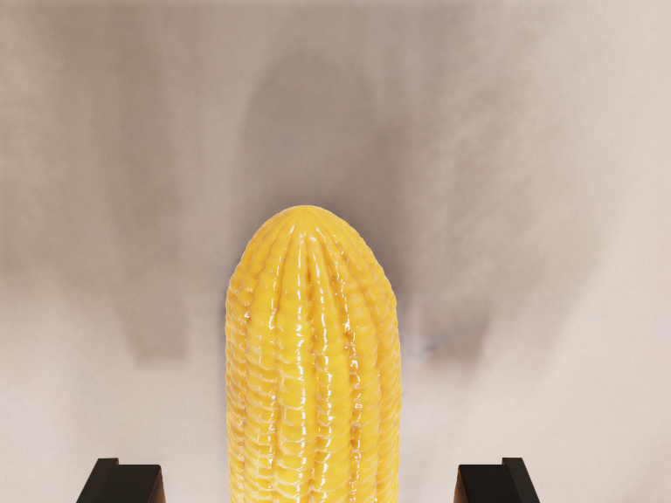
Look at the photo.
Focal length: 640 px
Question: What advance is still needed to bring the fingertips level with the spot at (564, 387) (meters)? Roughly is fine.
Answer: Looks like 0.03m.

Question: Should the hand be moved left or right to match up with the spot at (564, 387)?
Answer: For the spot at (564, 387), it's right.

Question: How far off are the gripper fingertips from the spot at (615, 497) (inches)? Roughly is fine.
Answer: Around 5in to the spot at (615, 497).

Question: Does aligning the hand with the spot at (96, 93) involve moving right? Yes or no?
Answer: No

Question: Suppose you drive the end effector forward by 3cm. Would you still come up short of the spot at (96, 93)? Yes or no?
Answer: No

